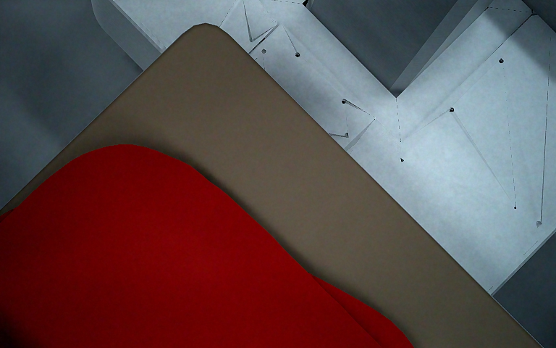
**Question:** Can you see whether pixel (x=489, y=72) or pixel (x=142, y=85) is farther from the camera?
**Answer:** Looks like pixel (x=489, y=72).

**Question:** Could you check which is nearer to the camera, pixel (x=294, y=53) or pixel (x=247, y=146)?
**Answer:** The nearer one is pixel (x=247, y=146).

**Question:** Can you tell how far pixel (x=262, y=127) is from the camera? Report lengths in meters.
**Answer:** 1.22 m.

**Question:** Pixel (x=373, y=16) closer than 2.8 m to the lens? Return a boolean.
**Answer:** True

